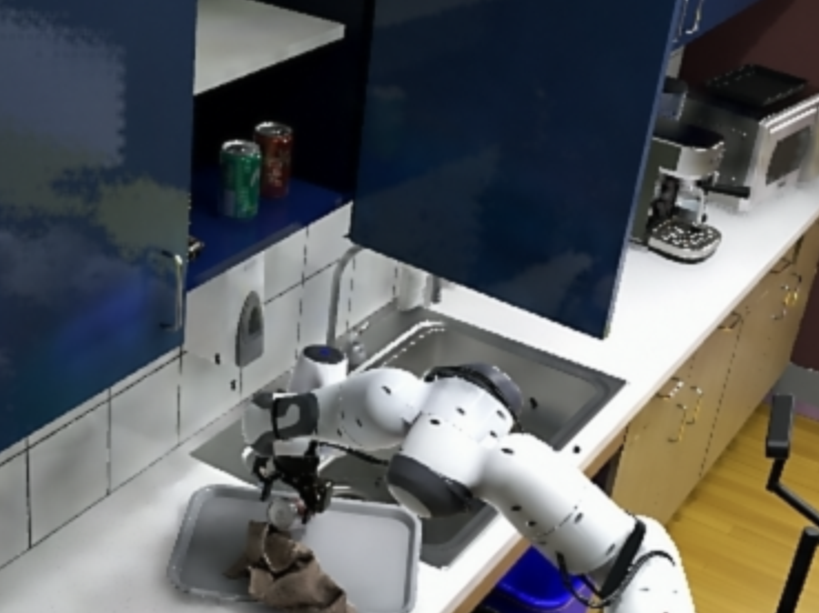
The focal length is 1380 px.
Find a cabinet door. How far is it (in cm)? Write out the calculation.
Position in the image: (746, 336)
Edges: (705, 475), (777, 278)
Size in pixels = sqrt((777 - 705)^2 + (475 - 278)^2) = 210 px
Actual size ≈ 60.6 cm
Distance from the camera = focal length * actual size / size in pixels = 1380 * 60.6 / 210 = 398.2 cm
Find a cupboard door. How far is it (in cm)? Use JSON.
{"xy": [553, 112], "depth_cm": 181.5}
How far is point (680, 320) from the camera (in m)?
3.240
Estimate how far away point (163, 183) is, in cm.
164.4
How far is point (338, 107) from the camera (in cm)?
202.9
